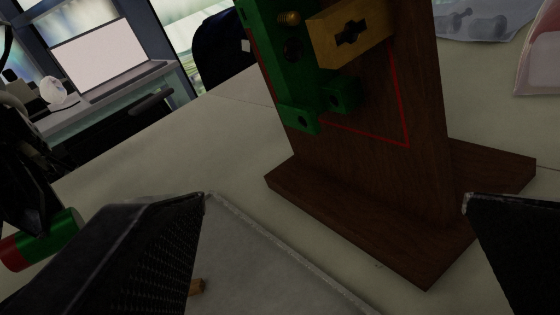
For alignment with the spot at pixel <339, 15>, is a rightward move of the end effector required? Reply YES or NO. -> YES
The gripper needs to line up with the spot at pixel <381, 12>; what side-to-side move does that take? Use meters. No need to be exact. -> Looks like 0.03 meters right.
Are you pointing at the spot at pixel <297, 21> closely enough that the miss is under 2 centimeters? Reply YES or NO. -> NO
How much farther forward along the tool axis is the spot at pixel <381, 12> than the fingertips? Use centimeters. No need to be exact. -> 9 centimeters ahead.
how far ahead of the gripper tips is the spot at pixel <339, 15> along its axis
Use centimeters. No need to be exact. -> Close to 8 centimeters.
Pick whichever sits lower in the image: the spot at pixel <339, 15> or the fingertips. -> In the image, the fingertips appear lower than the spot at pixel <339, 15>.
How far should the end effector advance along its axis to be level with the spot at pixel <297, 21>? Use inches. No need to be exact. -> 4 inches more.
